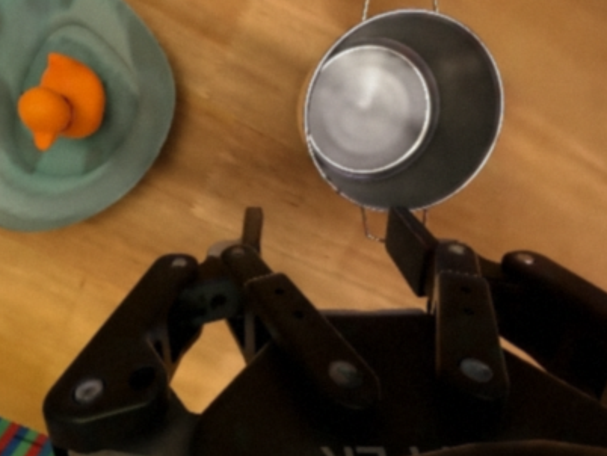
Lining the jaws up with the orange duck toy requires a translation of 5.3 inches to the left and 1.8 inches up.
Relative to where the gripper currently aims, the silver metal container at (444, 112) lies 3.3 inches to the right and 1.5 inches up.
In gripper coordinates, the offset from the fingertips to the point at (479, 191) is 4.8 inches to the right, 0.7 inches down and 3.3 inches forward.
